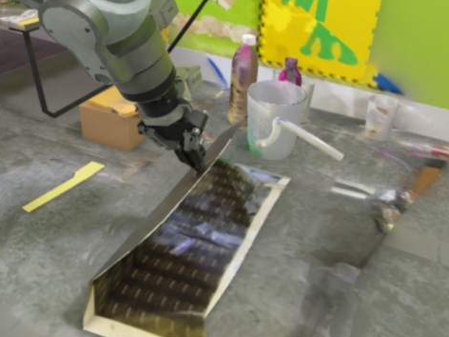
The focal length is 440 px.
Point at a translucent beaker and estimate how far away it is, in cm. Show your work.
Pixel: (380, 111)
Endpoints: (367, 114), (394, 120)
Size in pixels = √((394 - 367)² + (120 - 114)²) = 28 px
True size ≈ 6.7 cm
Depth = focal length × true size / size in pixels = 440 × 6.7 / 28 = 105.3 cm
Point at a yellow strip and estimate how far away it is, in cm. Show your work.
Pixel: (82, 173)
Endpoints: (27, 211), (98, 163)
Size in pixels = √((98 - 27)² + (211 - 163)²) = 86 px
True size ≈ 15.9 cm
Depth = focal length × true size / size in pixels = 440 × 15.9 / 86 = 81.3 cm
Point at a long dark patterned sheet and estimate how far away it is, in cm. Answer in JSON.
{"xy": [148, 280], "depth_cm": 62.4}
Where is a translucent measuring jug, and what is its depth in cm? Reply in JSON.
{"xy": [269, 122], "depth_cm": 88.7}
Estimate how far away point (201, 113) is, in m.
0.551
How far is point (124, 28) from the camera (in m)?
0.411
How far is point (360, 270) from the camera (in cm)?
69.0
